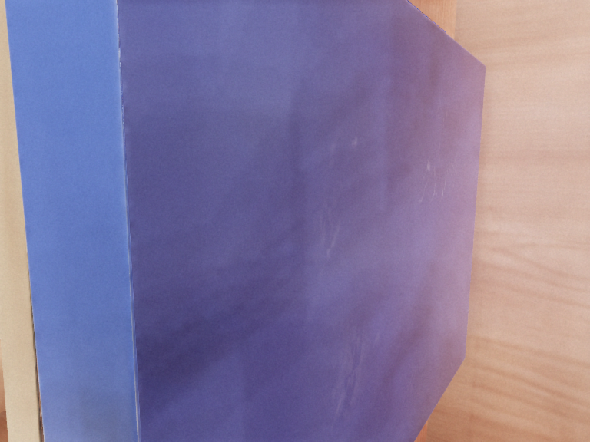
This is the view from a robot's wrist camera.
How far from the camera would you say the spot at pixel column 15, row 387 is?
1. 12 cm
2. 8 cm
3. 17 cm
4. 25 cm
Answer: 1.
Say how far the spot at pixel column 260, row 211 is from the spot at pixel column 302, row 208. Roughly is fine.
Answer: 2 cm
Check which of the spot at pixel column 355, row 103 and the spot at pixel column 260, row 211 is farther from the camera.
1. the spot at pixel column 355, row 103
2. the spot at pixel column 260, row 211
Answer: 1.
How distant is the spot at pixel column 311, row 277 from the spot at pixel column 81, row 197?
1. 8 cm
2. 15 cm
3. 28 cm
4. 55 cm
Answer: 1.
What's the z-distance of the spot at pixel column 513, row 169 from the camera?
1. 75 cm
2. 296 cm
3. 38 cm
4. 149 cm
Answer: 3.
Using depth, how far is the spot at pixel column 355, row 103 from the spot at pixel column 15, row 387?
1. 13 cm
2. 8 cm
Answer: 1.
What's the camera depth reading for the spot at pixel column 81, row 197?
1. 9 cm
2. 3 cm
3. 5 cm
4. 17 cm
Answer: 1.
